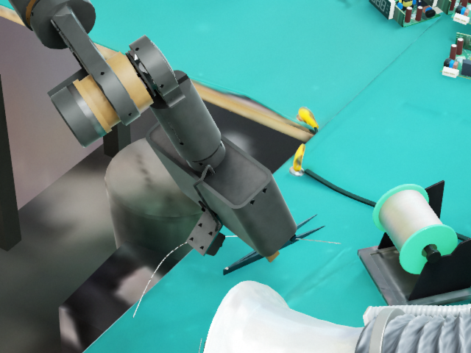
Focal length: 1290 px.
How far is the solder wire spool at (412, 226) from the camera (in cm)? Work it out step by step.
Physical size: about 4.9 cm
Endpoints: (391, 240), (434, 212)
Size in pixels = sqrt((434 - 391)^2 + (240 - 212)^2) = 51 px
Distance = focal length * physical size / size in pixels = 1290 * 4.9 / 51 = 123.9 cm
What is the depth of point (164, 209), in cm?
213.3
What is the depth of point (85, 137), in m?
1.049
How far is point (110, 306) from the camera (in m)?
2.047
